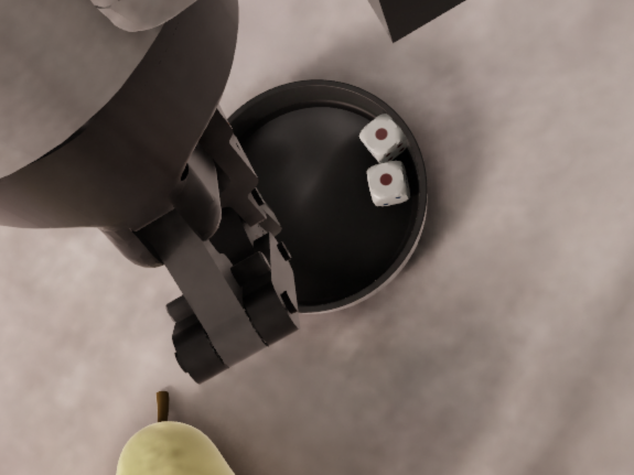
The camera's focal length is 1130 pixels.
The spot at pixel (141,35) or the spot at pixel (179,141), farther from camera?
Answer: spot at pixel (179,141)
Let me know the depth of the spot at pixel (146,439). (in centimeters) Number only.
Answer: 37.9
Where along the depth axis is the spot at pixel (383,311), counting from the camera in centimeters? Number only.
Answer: 39.7
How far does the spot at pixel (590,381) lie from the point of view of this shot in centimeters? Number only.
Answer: 37.5
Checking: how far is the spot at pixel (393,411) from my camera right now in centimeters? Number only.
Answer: 38.9
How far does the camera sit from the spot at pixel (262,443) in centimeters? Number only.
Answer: 39.7
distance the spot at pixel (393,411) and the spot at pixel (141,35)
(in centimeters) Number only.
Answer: 25.5
